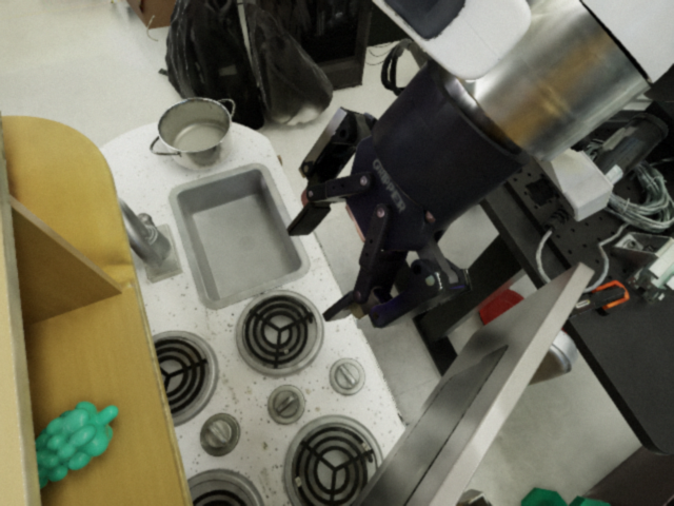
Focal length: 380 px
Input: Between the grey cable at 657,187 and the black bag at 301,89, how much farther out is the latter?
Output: 805mm
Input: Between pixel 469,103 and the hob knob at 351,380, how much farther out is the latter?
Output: 375mm
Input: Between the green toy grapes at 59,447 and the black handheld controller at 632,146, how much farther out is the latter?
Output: 263mm
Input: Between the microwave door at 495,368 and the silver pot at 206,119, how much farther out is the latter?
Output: 546mm
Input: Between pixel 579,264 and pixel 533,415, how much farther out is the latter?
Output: 889mm
